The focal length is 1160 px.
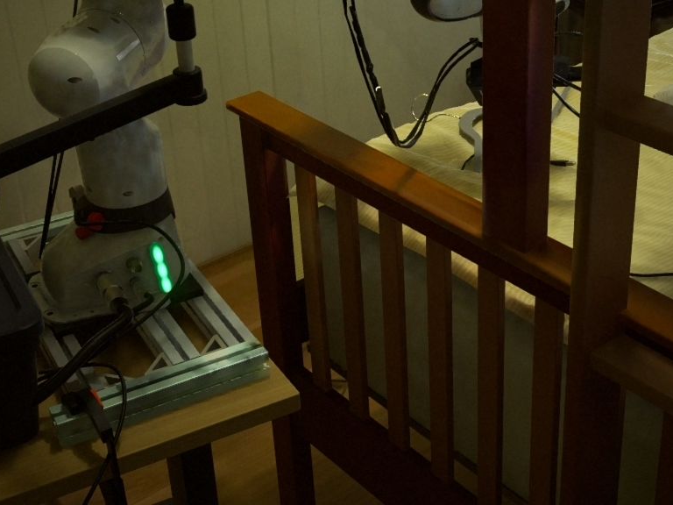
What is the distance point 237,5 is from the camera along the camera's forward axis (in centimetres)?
291.8

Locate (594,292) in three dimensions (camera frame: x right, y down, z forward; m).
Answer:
(0.267, 0.041, 1.196)

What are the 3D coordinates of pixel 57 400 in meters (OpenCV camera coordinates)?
(-0.351, 0.186, 1.474)

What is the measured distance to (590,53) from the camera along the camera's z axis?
106.5 cm

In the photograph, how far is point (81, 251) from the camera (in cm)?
154.0

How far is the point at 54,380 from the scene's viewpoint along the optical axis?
4.562 ft

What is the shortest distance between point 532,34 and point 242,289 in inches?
74.65

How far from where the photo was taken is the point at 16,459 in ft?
4.521

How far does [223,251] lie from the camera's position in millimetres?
3185

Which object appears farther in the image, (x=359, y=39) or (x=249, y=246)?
(x=249, y=246)

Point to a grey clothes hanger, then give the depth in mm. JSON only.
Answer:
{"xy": [468, 118], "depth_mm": 1900}

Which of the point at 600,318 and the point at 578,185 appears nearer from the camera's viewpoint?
the point at 578,185

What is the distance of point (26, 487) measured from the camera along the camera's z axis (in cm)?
133.6

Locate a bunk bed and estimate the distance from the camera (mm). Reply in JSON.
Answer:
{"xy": [603, 344], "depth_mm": 1244}

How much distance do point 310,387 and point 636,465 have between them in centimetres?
67.6

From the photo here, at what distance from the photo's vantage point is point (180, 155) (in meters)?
2.976

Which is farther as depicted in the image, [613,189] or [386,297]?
[386,297]

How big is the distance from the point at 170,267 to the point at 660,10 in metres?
2.203

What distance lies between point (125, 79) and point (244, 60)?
1.602 meters
